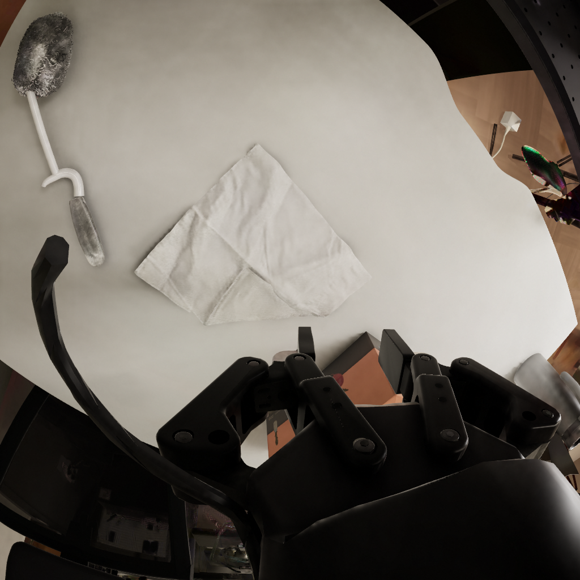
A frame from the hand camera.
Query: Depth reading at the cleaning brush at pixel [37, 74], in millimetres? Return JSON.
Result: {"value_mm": 162}
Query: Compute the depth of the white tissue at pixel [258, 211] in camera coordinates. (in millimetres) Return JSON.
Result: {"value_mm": 308}
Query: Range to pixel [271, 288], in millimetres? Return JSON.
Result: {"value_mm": 353}
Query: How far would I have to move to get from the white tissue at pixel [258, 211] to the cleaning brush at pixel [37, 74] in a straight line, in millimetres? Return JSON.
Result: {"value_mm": 297}
